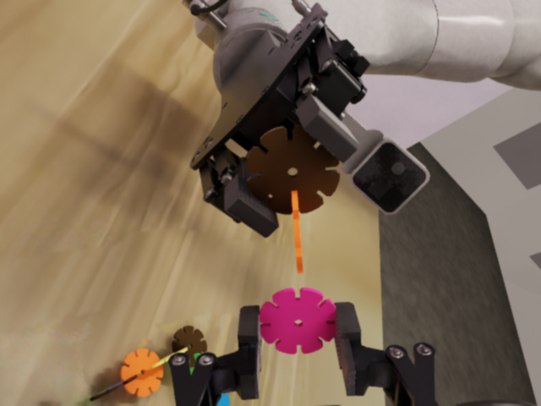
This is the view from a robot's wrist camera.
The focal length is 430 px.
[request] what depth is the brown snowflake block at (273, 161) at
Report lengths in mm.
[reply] Depth: 145 millimetres.
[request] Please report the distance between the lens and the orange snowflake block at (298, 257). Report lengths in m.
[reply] Looks like 0.144 metres.
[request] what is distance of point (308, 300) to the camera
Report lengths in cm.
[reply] About 16.9 centimetres from the camera.
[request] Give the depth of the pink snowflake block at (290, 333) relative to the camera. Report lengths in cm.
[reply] 17.6 centimetres or so.
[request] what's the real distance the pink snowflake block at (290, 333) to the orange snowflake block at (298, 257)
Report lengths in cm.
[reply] The distance is about 4.7 centimetres.
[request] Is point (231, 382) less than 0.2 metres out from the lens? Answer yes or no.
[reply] yes
